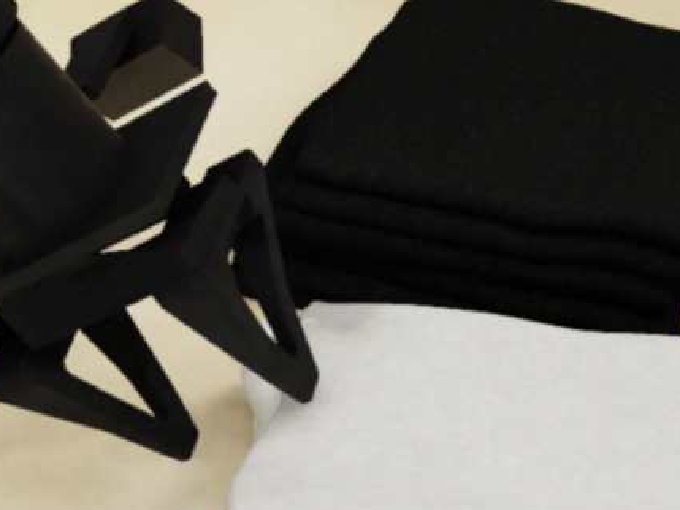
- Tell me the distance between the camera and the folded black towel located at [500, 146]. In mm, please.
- 835 millimetres
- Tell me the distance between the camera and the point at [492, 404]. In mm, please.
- 717 millimetres
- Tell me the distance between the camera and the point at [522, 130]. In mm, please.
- 844 millimetres
